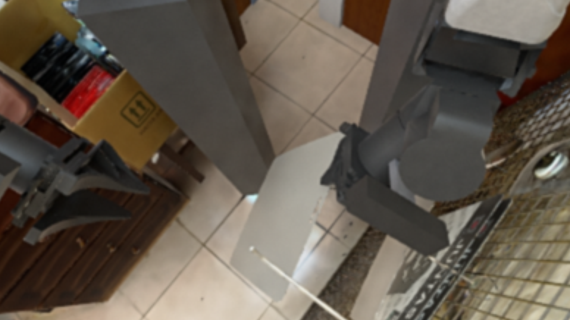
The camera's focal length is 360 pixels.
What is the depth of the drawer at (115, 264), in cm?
118.6
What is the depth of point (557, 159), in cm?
44.9
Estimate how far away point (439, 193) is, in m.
0.274
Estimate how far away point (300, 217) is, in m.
0.489
